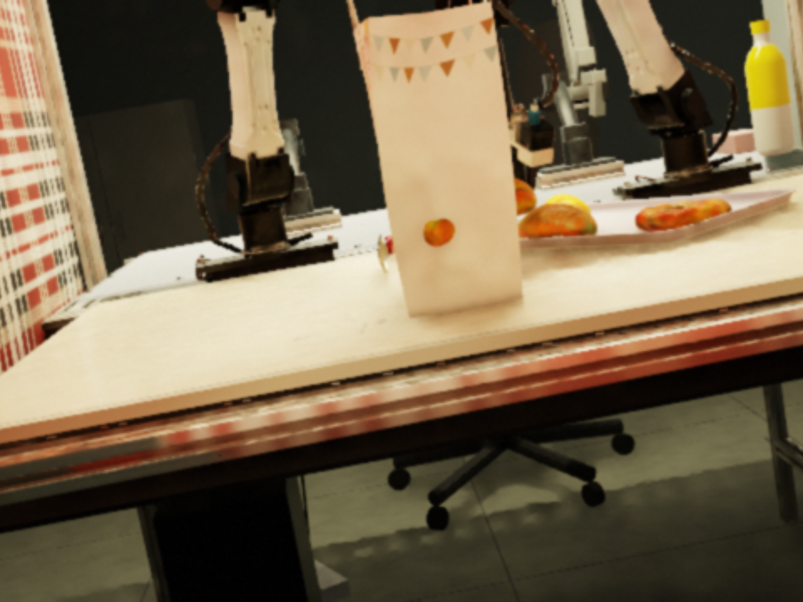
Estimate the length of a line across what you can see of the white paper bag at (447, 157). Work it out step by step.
Actual size ≈ 26.4 cm
Edge pixels: (421, 13), (474, 305)
Size in the image = √((474 - 421)² + (305 - 13)²) = 297 px
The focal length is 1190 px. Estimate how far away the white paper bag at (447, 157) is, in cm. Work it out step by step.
Distance from the camera = focal length · actual size / size in the image = 1190 · 26.4 / 297 = 105.8 cm
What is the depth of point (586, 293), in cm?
105.1
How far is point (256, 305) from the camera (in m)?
1.350
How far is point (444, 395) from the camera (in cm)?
91.5
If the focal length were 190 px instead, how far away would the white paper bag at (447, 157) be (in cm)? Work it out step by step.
Distance from the camera = focal length · actual size / size in the image = 190 · 26.4 / 297 = 16.9 cm
